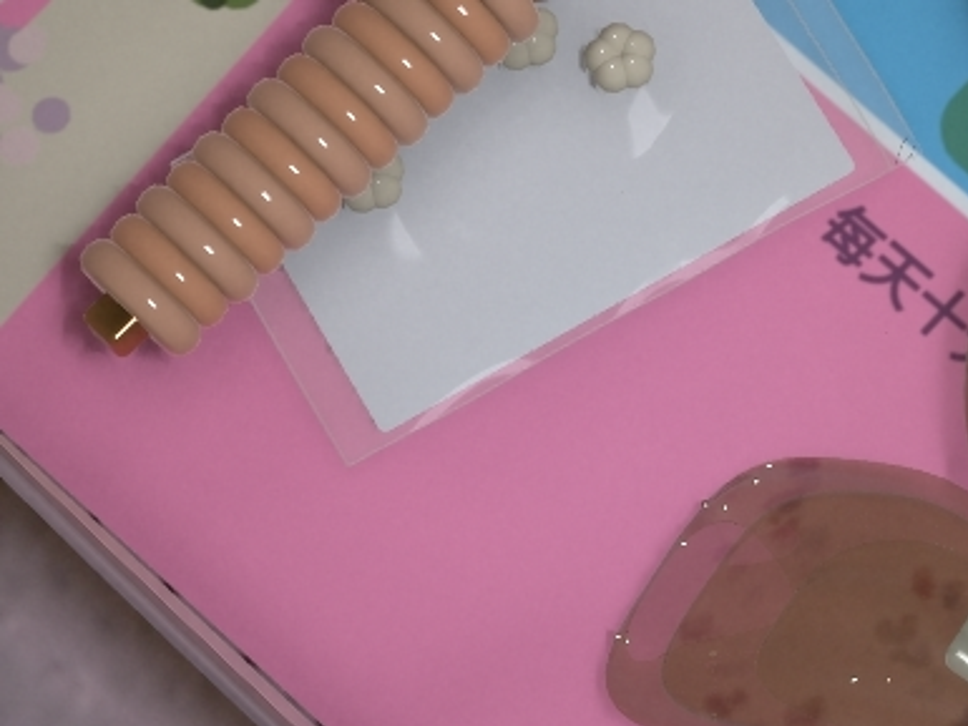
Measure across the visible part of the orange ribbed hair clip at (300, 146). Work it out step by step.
True size ~ 1.6 cm
Opposite edges: (250, 93), (348, 198)
Apparent size = sqrt((348 - 250)**2 + (198 - 93)**2) = 144 px
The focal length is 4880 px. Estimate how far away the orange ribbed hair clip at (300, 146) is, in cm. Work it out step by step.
Distance = focal length * true size / apparent size = 4880 * 1.6 / 144 = 54.2 cm
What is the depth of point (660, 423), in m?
0.565
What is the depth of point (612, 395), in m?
0.566
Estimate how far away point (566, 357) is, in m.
0.567
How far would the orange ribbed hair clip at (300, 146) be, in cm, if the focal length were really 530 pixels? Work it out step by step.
Distance = focal length * true size / apparent size = 530 * 1.6 / 144 = 5.9 cm
